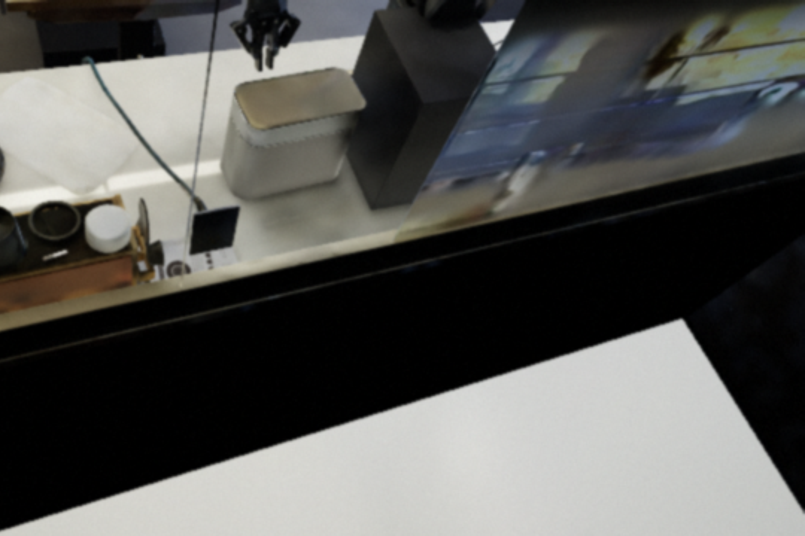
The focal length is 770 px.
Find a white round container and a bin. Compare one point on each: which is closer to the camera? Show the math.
White round container: at (106, 222), depth ≈ 115.6 cm
Bin: at (337, 101), depth ≈ 141.4 cm
Depths: 115.6 < 141.4
Answer: white round container
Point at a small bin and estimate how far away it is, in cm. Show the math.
Pixel: (291, 170)
Opposite edges: (220, 154), (339, 166)
Apparent size = √((339 - 220)² + (166 - 154)²) = 120 px
Real size ≈ 24.1 cm
Distance = focal length · real size / apparent size = 770 · 24.1 / 120 = 154.6 cm
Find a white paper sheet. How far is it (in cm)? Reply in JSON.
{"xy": [36, 116], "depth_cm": 150.7}
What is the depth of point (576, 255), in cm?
168.2
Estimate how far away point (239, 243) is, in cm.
146.9
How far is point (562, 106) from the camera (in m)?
1.220
